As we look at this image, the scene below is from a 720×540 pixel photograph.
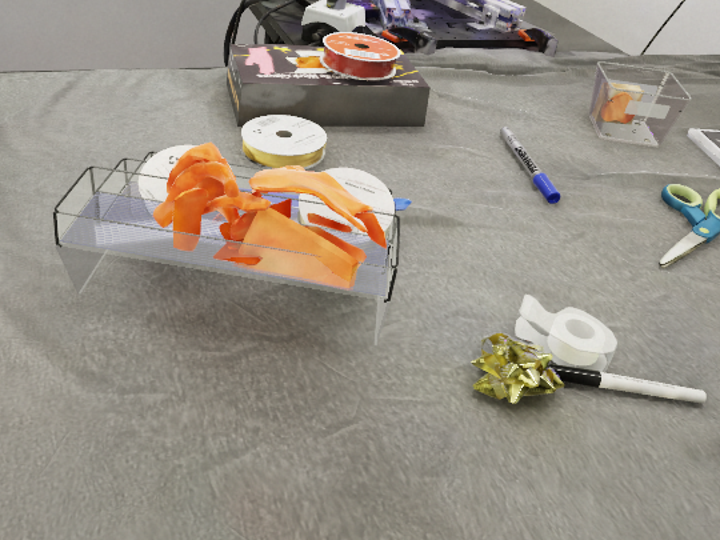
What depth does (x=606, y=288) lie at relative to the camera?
2.330 ft

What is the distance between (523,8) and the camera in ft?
4.126

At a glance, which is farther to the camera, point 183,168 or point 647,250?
point 647,250

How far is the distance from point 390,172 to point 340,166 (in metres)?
0.057

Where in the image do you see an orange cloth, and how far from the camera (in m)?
(199, 183), 0.533 m

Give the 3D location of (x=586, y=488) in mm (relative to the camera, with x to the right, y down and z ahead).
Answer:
(150, 146, 513)

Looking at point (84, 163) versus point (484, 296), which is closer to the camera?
point (484, 296)

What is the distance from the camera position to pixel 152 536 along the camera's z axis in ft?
1.411

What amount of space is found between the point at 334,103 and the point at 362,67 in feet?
0.182

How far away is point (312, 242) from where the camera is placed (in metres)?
0.501

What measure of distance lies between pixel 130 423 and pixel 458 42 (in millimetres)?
921

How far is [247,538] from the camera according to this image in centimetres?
44.1

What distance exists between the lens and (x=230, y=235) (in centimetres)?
52.7

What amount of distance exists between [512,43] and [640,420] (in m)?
0.841

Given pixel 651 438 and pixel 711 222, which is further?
pixel 711 222

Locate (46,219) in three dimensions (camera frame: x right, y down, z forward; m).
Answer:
(-0.300, -0.048, 0.661)

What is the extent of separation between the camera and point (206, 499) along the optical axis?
45.6 cm

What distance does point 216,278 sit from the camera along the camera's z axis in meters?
0.631
